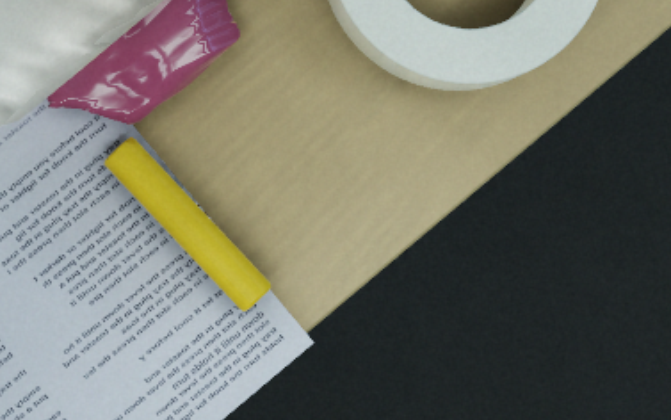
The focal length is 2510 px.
The camera sees the spot at 107,308 at a depth of 118.5 centimeters.
The depth at the yellow marker @ 143,187 is 116.9 centimeters.
Comparing how far the spot at 429,276 and the spot at 145,209 are from the camera, the farther is the spot at 429,276.
